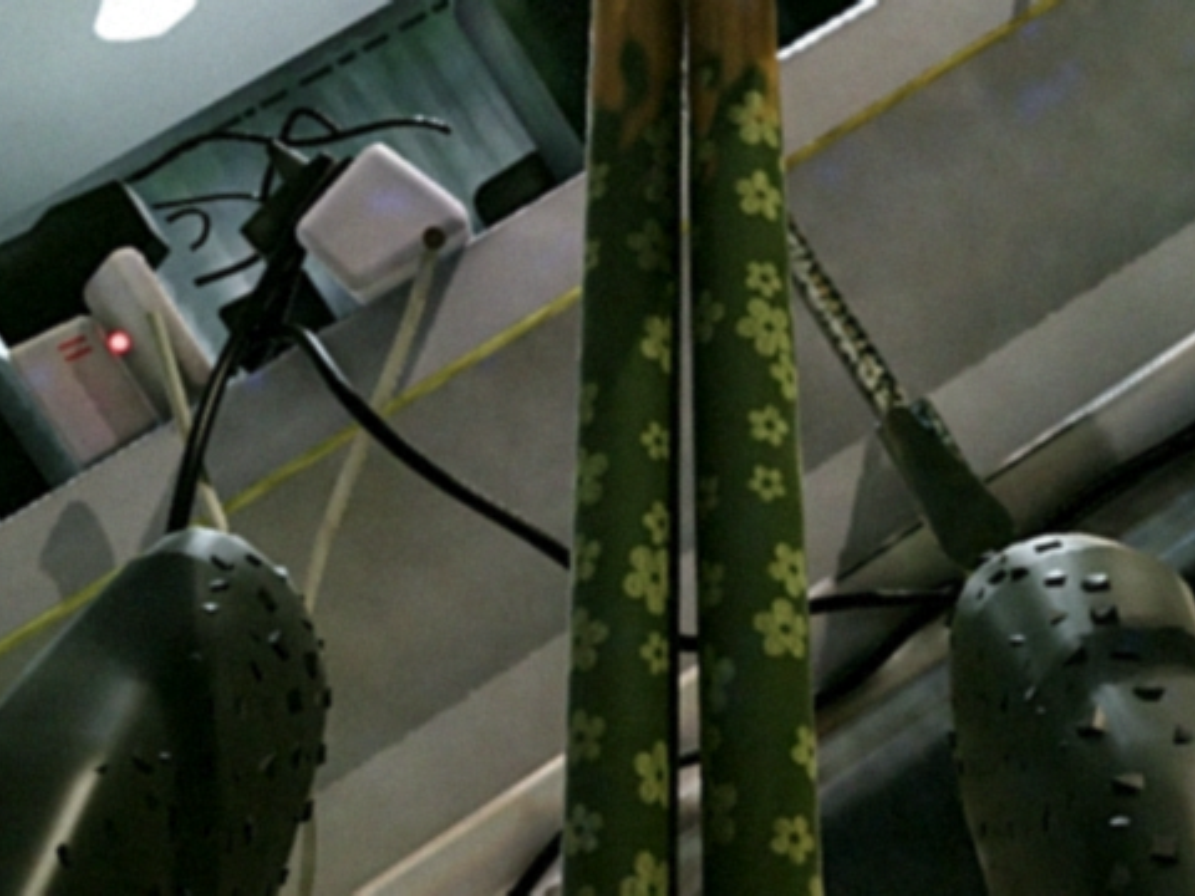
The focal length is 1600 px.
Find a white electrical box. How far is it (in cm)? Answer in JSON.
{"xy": [382, 187], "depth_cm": 64.2}
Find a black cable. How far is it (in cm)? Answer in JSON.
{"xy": [424, 466], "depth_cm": 59.6}
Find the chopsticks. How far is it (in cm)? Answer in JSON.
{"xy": [735, 197], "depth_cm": 12.1}
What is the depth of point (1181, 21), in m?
0.780
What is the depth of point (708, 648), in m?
0.109
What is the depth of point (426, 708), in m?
0.708
